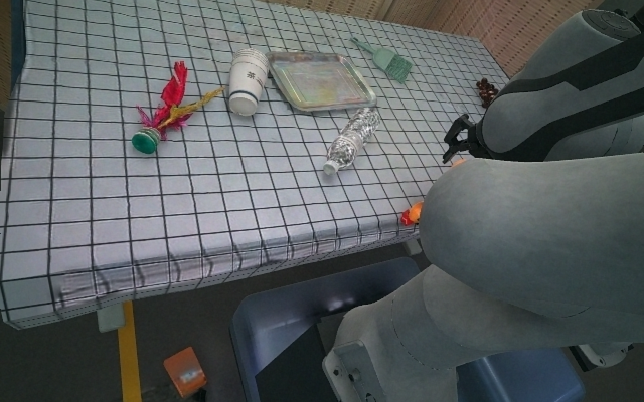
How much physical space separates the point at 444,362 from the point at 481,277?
0.597 ft

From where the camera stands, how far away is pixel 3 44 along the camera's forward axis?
1.110m

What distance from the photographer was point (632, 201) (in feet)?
0.722

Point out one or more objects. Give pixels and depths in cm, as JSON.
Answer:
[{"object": "green hand brush", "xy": [381, 56], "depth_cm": 107.9}, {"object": "clear plastic bottle", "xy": [364, 121], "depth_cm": 80.2}, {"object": "silver metal tray", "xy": [307, 91], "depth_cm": 87.6}, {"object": "orange box", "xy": [179, 369], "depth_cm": 110.9}, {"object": "colourful feather shuttlecock", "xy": [143, 141], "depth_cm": 61.1}]

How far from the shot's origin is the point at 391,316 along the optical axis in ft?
1.512

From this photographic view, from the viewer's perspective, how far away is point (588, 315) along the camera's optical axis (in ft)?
0.969

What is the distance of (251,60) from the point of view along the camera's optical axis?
0.760 meters

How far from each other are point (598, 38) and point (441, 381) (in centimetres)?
43.0

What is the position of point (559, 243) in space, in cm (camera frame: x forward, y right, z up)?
(24.3, 15.1, -2.7)

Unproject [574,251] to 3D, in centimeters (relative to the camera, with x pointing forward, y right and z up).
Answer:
(23.9, 15.7, -3.2)

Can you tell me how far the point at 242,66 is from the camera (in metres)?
0.749

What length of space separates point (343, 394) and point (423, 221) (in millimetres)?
324

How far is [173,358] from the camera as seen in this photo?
3.670ft

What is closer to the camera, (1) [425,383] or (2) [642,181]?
(2) [642,181]

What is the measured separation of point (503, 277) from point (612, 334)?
12.6 cm

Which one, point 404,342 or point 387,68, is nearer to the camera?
point 404,342

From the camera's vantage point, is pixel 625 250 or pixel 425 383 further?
pixel 425 383

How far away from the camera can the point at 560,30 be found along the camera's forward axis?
0.451 m
